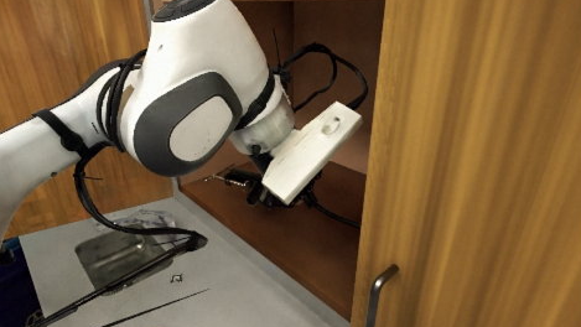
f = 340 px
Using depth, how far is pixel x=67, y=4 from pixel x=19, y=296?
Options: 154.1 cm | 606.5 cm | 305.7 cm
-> 154.1 cm
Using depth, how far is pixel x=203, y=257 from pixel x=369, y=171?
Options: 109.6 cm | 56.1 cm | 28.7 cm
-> 109.6 cm
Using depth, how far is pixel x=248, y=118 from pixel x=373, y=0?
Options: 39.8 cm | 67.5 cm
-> 39.8 cm
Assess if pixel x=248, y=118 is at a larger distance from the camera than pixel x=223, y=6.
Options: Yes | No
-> Yes
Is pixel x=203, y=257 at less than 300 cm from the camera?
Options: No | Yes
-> Yes
